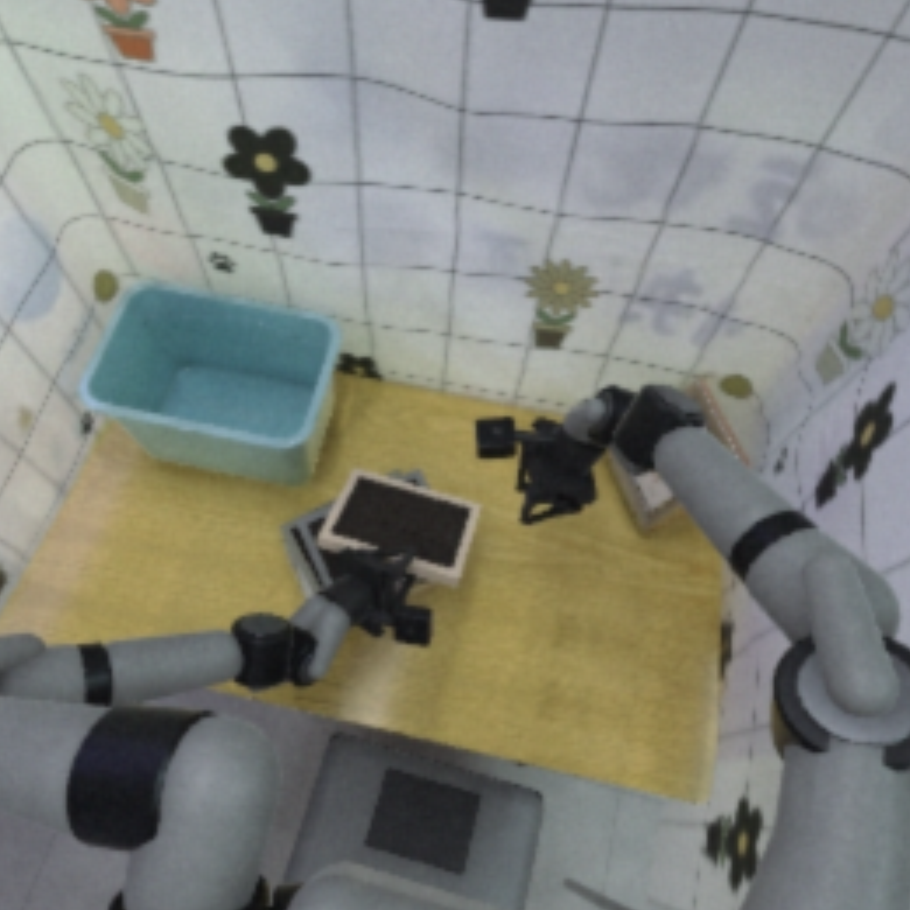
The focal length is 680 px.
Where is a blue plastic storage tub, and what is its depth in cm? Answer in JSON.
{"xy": [243, 358], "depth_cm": 106.7}
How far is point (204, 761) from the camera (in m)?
0.398
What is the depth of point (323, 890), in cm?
41.2
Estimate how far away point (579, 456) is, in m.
0.711
